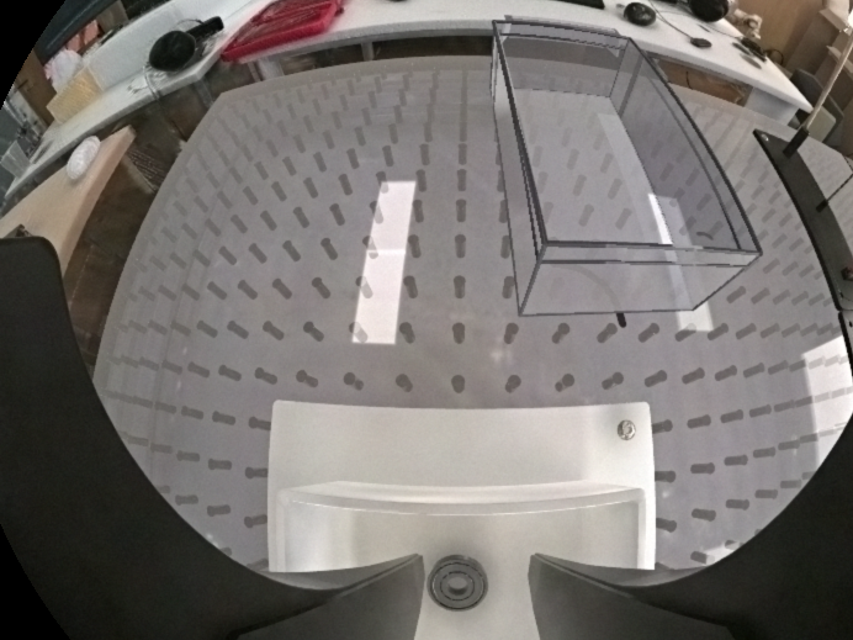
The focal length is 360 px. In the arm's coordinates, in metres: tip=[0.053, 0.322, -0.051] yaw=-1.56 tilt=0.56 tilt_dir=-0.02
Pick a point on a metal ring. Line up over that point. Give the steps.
Metal ring: at (441, 576)
Spot straight below the gripper: (474, 539)
Gap right in the picture ≈ -0.012 m
Gap up in the picture ≈ -0.015 m
Picture right, in the arm's axes = (cos(yaw), sin(yaw)) = (cos(-1.56), sin(-1.56)) = (0.011, -1.000)
Picture up, in the arm's axes = (-sin(yaw), cos(yaw)) = (1.000, 0.011)
Move = gap right · picture right + gap up · picture up = -0.012 · (0.011, -1.000) + (-0.015) · (1.000, 0.011) = (-0.015, 0.012) m
Goal = tip + move = (0.053, 0.322) + (-0.015, 0.012) = (0.038, 0.334) m
Length of the move = √((-0.015)² + 0.012²) = 0.019 m
Lined up before the move (within 0.02 m)? 0.019 < 0.02, so yes
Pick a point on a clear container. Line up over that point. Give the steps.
Clear container: at (641, 184)
Spot straight below the gripper: (474, 539)
Gap right in the picture ≈ 0.109 m
Gap up in the picture ≈ 0.191 m
Picture right, in the arm's axes = (cos(yaw), sin(yaw)) = (cos(-1.56), sin(-1.56)) = (0.011, -1.000)
Picture up, in the arm's axes = (-sin(yaw), cos(yaw)) = (1.000, 0.011)
Move = gap right · picture right + gap up · picture up = 0.109 · (0.011, -1.000) + 0.191 · (1.000, 0.011) = (0.192, -0.107) m
Goal = tip + move = (0.053, 0.322) + (0.192, -0.107) = (0.245, 0.215) m
Length of the move = √(0.192² + (-0.107)²) = 0.220 m
Lined up before the move (within 0.02 m)? 0.220 ≥ 0.02, so no
